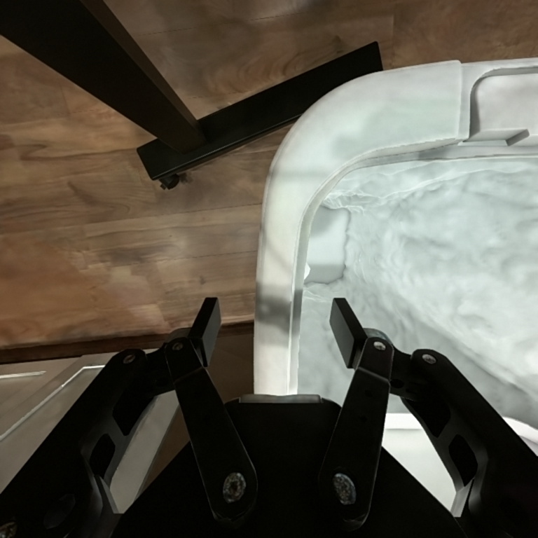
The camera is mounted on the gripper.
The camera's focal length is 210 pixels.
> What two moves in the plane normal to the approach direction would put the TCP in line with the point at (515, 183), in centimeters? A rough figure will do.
Right 26 cm, up 7 cm
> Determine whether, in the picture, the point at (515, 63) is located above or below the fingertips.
Above
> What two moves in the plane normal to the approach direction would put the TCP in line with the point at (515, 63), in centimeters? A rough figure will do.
Right 12 cm, up 14 cm
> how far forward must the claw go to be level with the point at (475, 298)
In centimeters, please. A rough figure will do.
11 cm
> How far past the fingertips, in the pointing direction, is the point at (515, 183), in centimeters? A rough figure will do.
12 cm
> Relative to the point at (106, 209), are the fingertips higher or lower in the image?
Lower
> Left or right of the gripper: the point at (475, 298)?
Right
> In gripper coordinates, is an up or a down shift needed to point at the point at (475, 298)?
Down
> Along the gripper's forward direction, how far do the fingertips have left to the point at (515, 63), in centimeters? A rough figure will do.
2 cm
